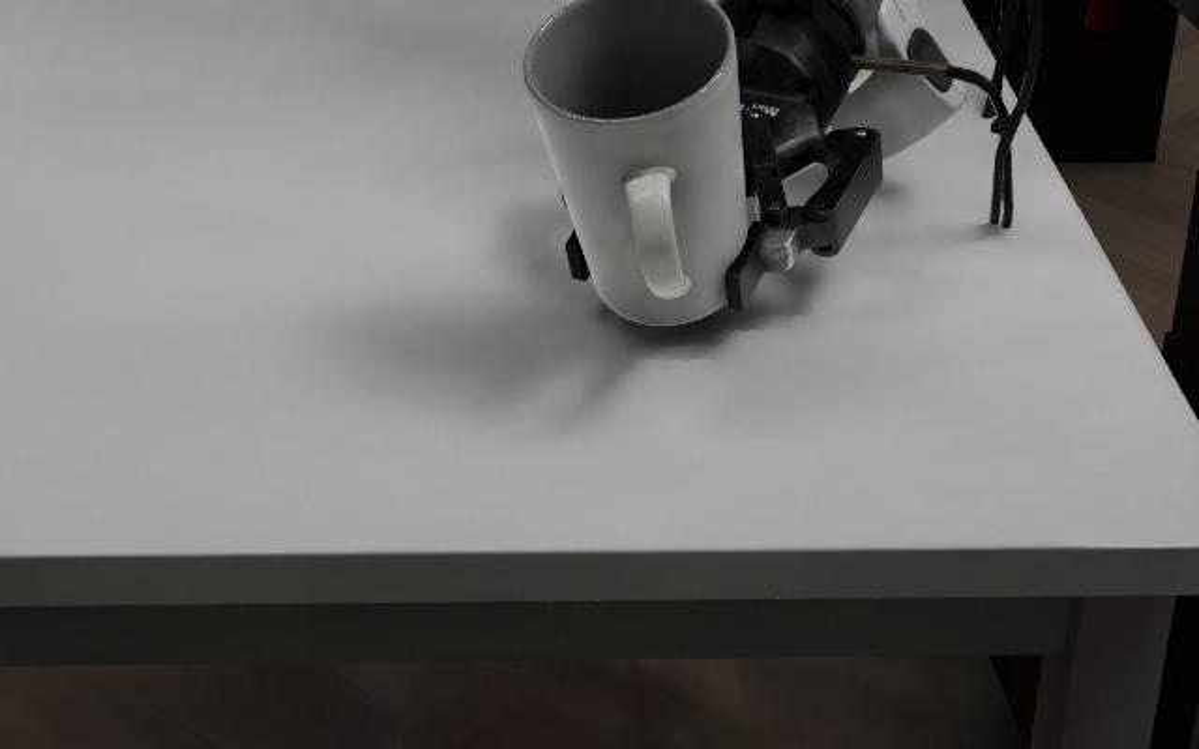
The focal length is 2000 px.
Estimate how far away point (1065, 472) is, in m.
0.776
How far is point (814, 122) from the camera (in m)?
0.898
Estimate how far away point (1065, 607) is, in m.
0.762
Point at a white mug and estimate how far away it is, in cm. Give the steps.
Location: (658, 240)
Endpoints: (554, 167), (743, 155)
Size in the image = √((743 - 554)² + (167 - 155)²) = 189 px
Actual size ≈ 7.7 cm
Depth = focal length × actual size / size in the image = 2000 × 7.7 / 189 = 81.5 cm
